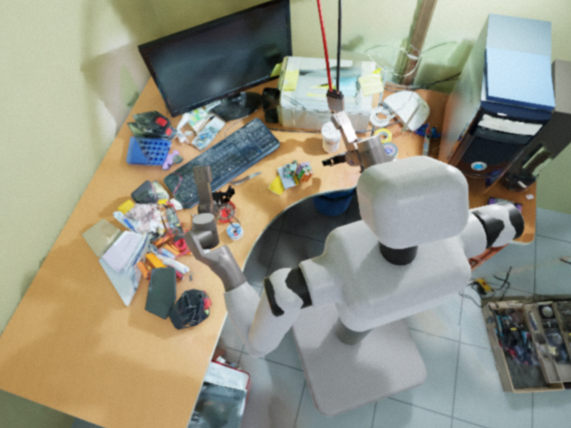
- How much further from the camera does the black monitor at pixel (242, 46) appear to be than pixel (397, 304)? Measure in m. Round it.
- ~0.6 meters
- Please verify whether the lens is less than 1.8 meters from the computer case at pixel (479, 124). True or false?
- True
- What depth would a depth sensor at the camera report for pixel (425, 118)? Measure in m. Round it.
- ~1.5 meters
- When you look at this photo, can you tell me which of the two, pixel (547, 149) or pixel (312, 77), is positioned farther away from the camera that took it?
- Pixel (312, 77)
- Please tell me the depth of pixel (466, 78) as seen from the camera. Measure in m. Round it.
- ~1.3 meters
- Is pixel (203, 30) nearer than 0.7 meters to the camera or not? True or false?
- False
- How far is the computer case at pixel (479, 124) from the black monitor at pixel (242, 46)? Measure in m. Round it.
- ~0.8 meters
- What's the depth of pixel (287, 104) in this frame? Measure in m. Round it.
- ~1.4 meters
